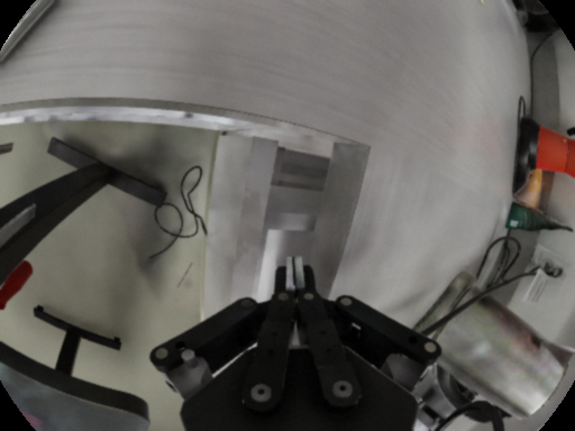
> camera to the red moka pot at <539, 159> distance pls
It's about 25.0 centimetres away.
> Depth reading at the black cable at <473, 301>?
Depth: 21.1 centimetres.
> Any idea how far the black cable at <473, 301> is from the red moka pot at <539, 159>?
36.0 centimetres or so.
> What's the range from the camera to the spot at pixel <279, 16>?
Depth: 8.0 centimetres.
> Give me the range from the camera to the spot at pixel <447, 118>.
Depth: 15.1 centimetres.
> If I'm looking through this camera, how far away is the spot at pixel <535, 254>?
Close to 34.2 centimetres.
